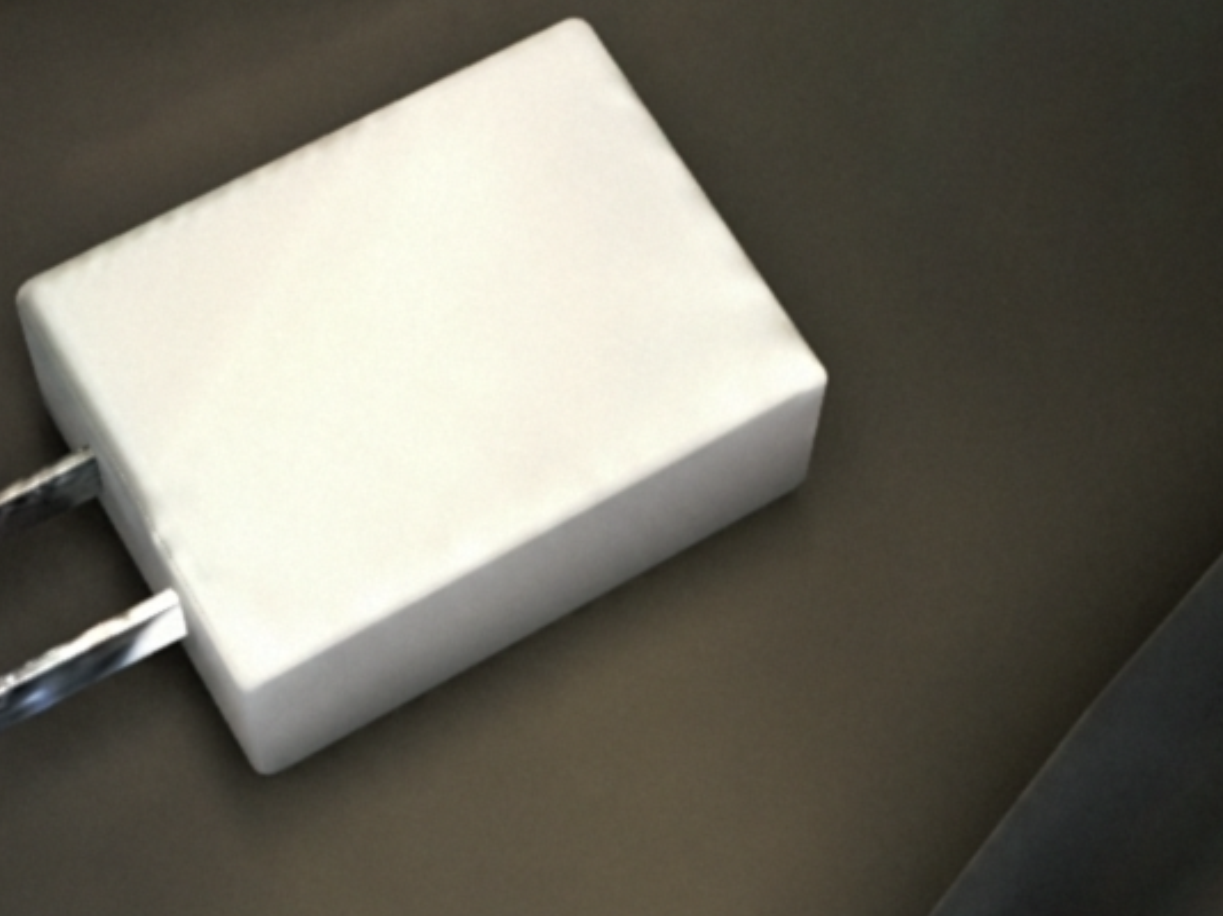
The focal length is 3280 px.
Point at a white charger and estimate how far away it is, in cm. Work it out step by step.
Location: (351, 514)
Edge pixels: (210, 192), (469, 666)
Size in the image = sqrt((469 - 210)**2 + (666 - 192)**2) = 540 px
Real size ~ 4.0 cm
Distance = focal length * real size / size in the image = 3280 * 4.0 / 540 = 24.3 cm
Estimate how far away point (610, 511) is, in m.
0.235
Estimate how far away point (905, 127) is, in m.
0.272
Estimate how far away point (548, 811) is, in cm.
24.2
